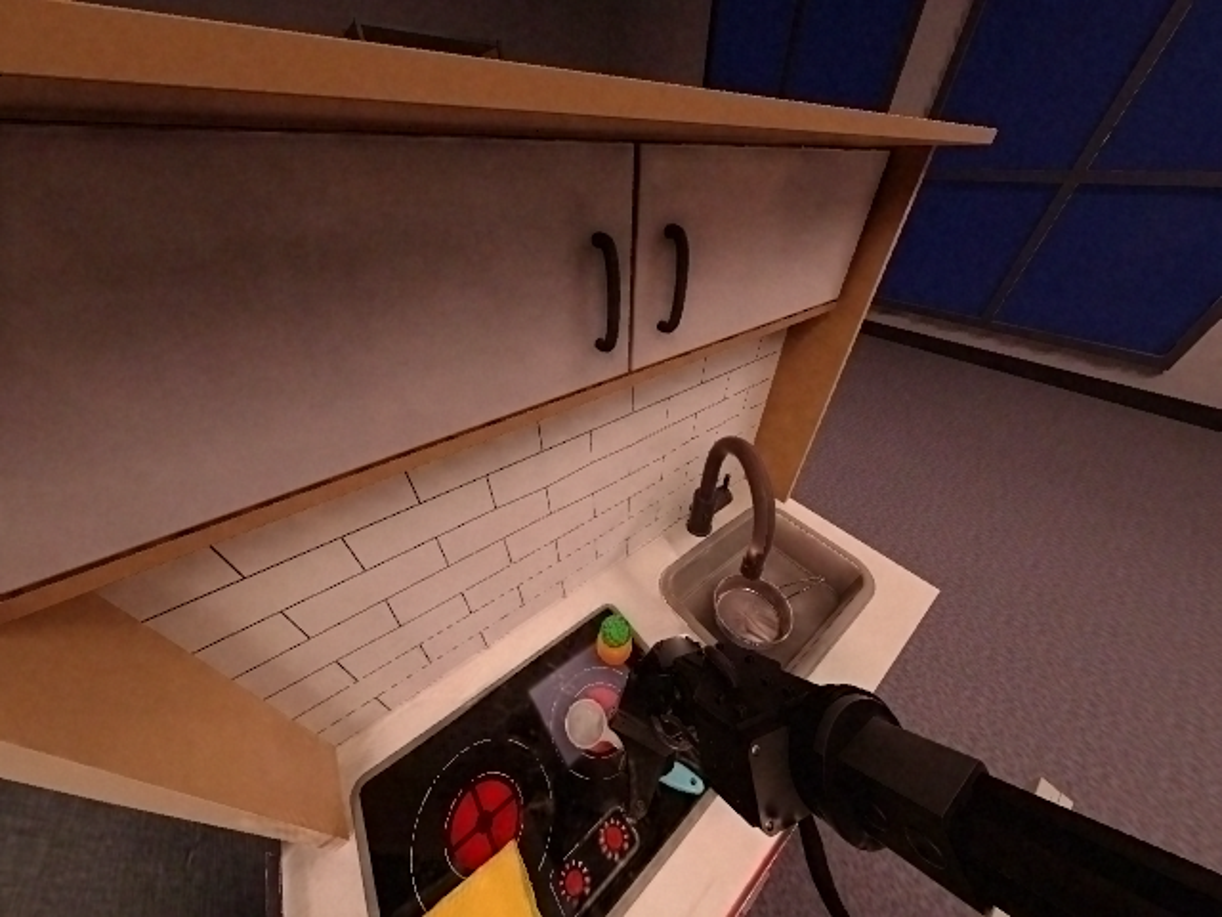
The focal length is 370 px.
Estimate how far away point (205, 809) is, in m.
0.189
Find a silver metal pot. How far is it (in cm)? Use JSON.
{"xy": [743, 618], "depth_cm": 48.9}
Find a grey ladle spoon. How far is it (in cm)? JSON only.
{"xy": [589, 728], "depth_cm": 33.8}
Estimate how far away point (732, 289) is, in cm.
28.5
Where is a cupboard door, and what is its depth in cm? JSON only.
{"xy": [728, 234], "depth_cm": 25.4}
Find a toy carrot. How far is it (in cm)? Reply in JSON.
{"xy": [619, 633], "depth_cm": 36.3}
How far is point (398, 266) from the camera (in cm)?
15.0
